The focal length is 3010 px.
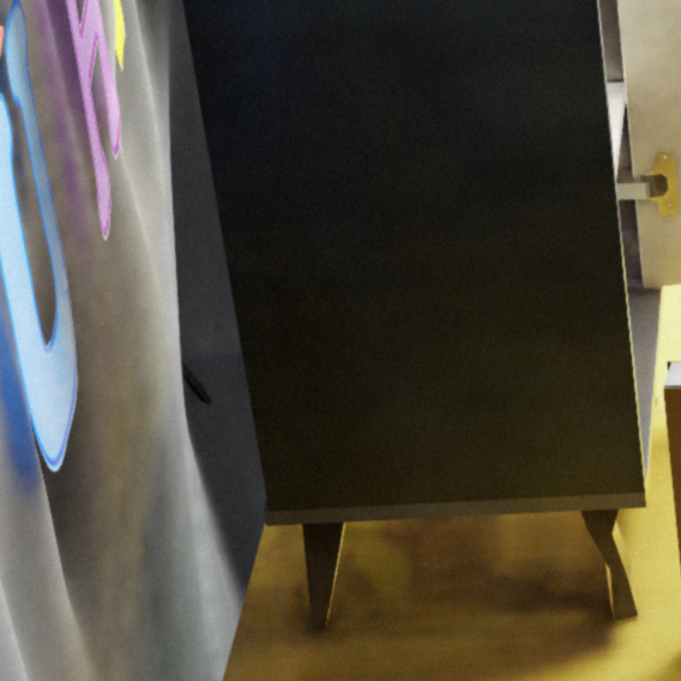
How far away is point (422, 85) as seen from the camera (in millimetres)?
2322

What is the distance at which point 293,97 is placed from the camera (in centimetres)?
234.1

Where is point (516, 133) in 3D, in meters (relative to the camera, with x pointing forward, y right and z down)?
(2.331, 0.136, -0.159)

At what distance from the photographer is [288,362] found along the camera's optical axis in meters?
2.452

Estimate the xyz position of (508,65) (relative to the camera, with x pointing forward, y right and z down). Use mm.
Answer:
(2305, 128, -210)

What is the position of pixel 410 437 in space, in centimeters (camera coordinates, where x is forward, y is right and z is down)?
(247.1, 5.8, 7.9)

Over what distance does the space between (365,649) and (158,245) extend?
65.5 cm

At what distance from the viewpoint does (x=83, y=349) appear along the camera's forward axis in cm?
256.5

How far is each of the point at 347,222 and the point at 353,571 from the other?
41.6 cm

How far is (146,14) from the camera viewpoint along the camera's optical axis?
3403 millimetres

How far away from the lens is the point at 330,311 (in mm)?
2425

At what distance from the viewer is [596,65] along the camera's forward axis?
2296 mm

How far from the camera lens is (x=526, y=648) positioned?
2.528 meters

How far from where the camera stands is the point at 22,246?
2.148 m
